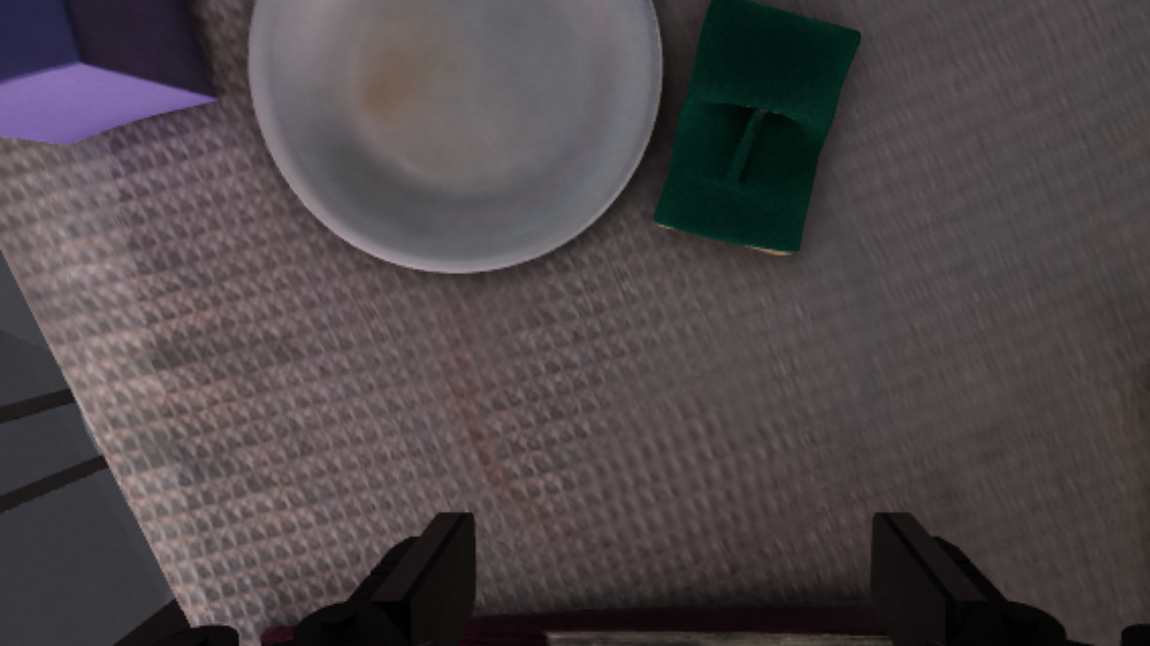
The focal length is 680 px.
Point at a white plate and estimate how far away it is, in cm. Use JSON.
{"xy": [418, 57], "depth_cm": 29.8}
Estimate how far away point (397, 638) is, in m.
0.096
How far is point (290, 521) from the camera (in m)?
0.316
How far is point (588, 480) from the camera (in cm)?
31.5
